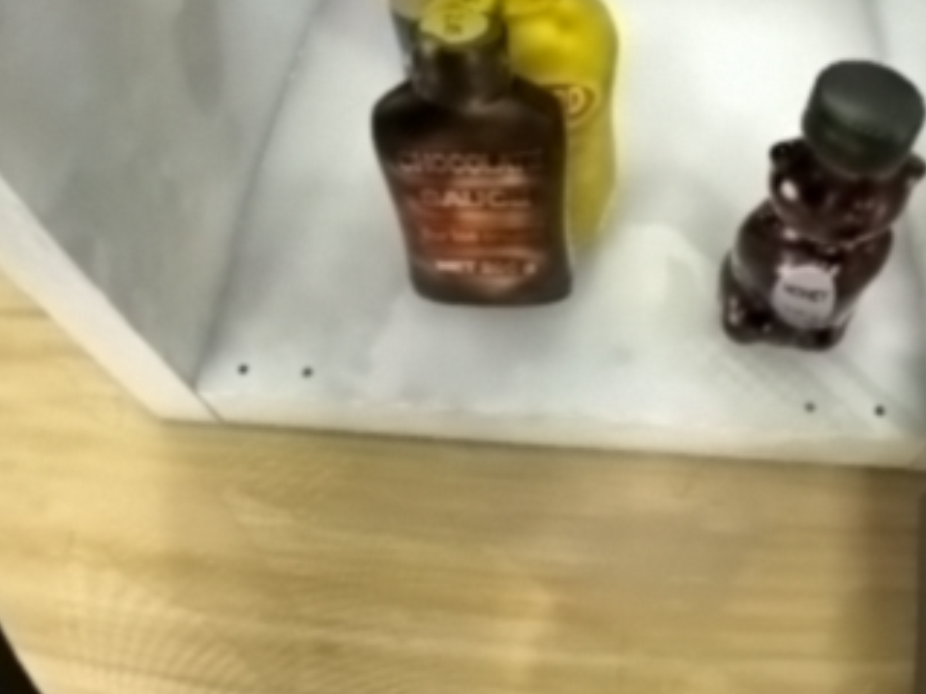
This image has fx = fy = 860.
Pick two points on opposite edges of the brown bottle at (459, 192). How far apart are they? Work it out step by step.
Actual span ≈ 6.7 cm
Opposite edges: (388, 195), (568, 188)
Apparent span = √((568 − 388)² + (195 − 188)²) = 180 px
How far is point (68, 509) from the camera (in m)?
0.380
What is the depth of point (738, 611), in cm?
37.2
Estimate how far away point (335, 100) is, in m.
0.428
